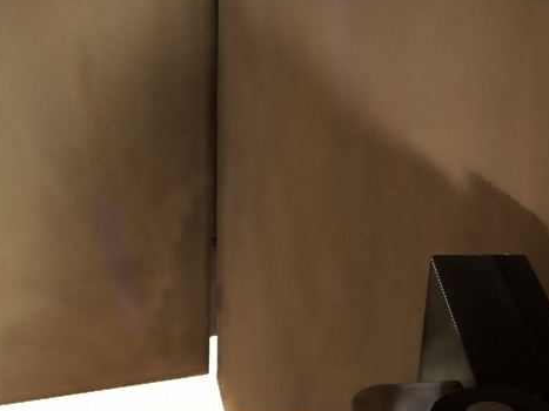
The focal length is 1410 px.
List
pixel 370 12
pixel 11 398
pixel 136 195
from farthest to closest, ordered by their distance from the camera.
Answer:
pixel 11 398
pixel 136 195
pixel 370 12

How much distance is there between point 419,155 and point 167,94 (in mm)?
235

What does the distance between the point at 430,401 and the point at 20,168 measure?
0.35m

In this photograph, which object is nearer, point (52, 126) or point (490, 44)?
point (490, 44)

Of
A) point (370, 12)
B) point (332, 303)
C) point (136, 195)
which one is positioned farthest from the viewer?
point (136, 195)

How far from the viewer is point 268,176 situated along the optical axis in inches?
15.18

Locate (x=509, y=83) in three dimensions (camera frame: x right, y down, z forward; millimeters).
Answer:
(31, -16, 190)

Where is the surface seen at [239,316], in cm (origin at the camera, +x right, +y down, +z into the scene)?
(-1.2, 3.8, 48.2)

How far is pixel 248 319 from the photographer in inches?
18.13

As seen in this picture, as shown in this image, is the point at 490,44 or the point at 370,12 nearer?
the point at 490,44

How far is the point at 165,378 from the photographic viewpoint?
57.3 centimetres

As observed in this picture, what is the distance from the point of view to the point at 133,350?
0.56m

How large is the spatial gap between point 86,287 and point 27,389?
64 mm

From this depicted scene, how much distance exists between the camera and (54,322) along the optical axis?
0.53 metres

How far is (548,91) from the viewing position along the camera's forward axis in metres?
0.18

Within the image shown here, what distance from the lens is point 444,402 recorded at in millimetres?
129

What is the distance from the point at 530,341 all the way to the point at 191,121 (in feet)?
1.10

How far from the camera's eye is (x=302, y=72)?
0.32 metres

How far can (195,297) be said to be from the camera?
21.27 inches

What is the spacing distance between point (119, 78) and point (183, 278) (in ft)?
0.34

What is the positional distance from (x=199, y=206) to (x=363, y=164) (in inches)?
9.14

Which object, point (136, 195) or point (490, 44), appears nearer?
point (490, 44)

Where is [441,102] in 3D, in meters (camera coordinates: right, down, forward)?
(0.026, -0.016, 0.221)
